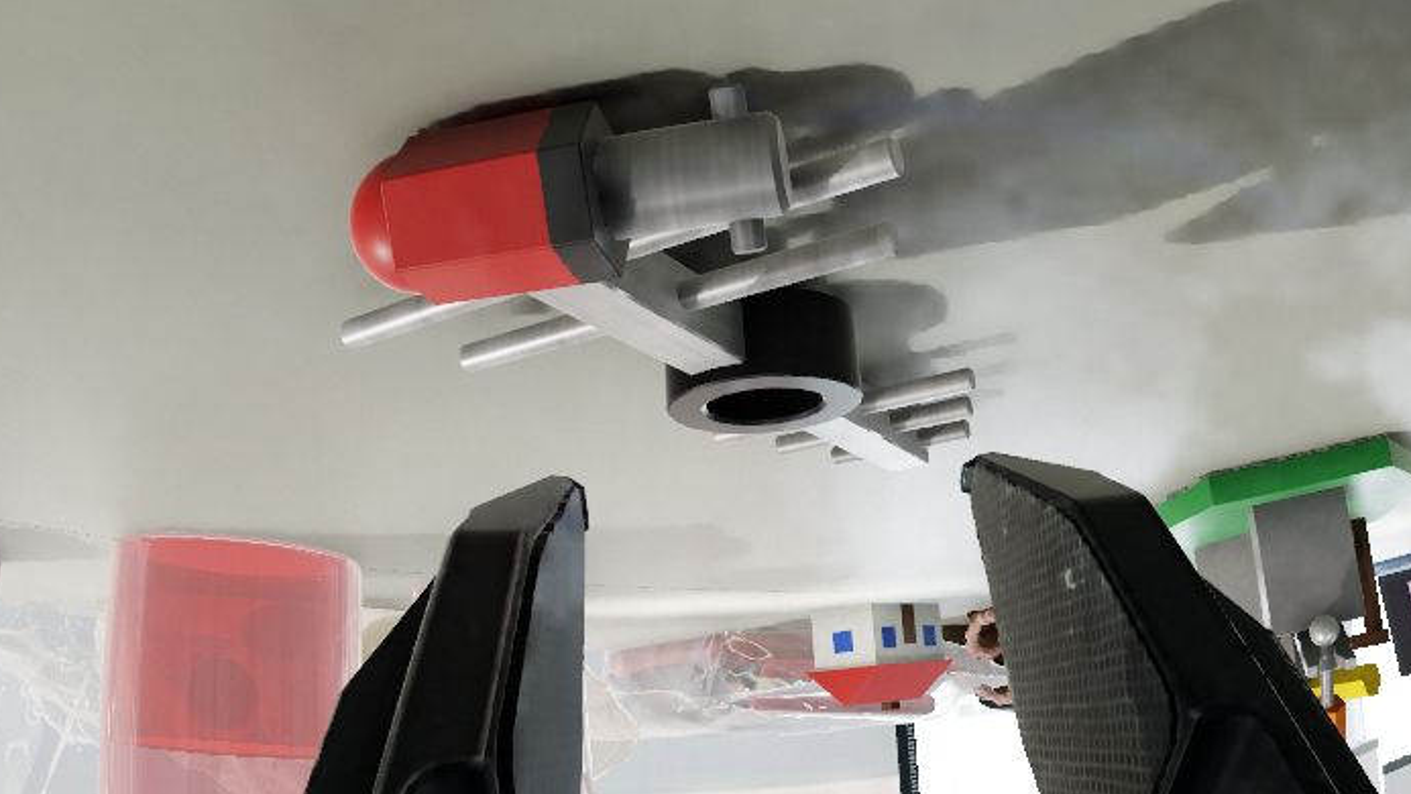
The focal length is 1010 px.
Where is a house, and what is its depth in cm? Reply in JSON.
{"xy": [882, 672], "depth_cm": 50.9}
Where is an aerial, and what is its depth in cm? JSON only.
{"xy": [778, 334], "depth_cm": 12.3}
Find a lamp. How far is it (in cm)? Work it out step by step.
Location: (593, 198)
Opposite edges: (555, 106), (581, 284)
Size in the image = √((581 - 555)² + (284 - 106)²) = 180 px
Actual size ≈ 1.6 cm
Distance from the camera = focal length × actual size / size in the image = 1010 × 1.6 / 180 = 9.0 cm
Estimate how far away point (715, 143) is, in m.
0.081
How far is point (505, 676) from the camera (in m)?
0.062
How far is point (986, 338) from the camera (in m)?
0.150
